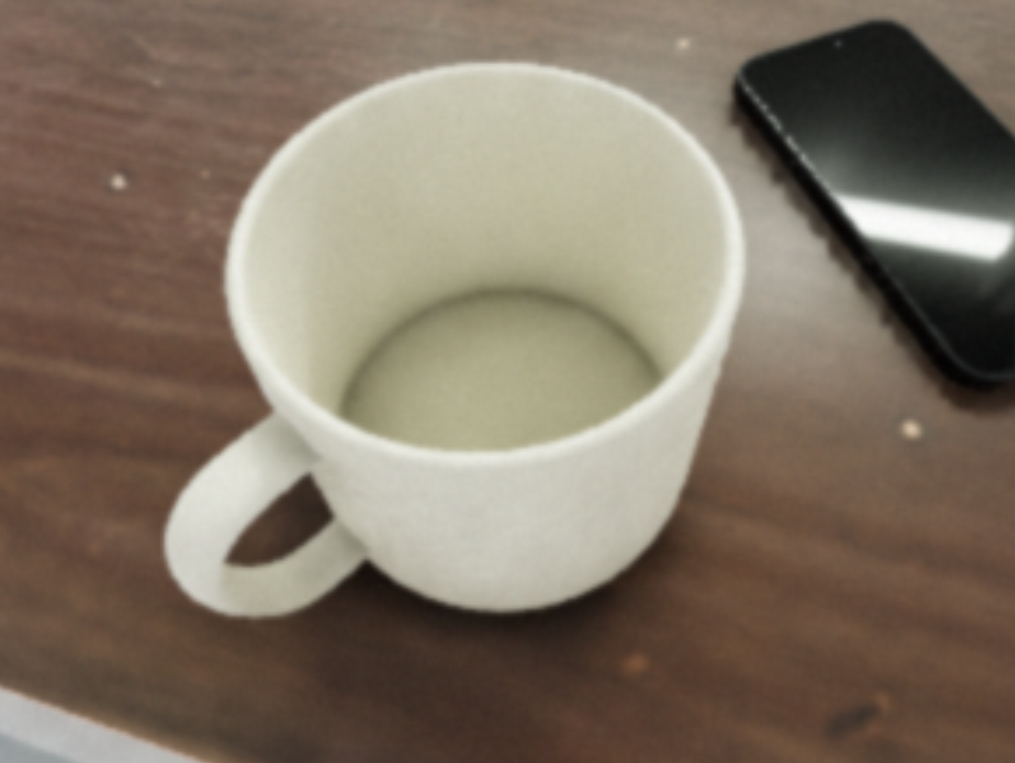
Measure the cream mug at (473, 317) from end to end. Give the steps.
Real span: about 11.6 cm
Endpoints: (414, 591), (529, 66)
Span in pixels = sqrt((529 - 414)^2 + (591 - 66)^2) = 537 px
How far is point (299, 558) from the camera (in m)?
0.150
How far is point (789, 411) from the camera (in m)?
0.192
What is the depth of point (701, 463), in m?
0.186
